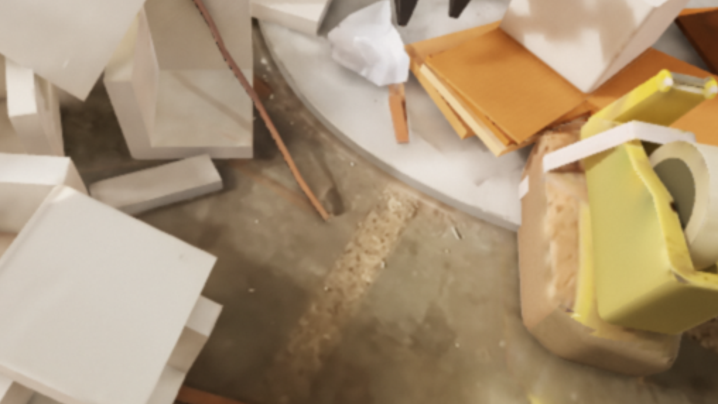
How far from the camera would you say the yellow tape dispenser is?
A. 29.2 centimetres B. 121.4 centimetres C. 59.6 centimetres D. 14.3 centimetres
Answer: C
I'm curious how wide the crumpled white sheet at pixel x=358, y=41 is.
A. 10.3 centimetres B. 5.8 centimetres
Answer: A
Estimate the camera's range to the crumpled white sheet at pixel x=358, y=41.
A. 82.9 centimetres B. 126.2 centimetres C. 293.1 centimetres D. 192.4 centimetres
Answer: A
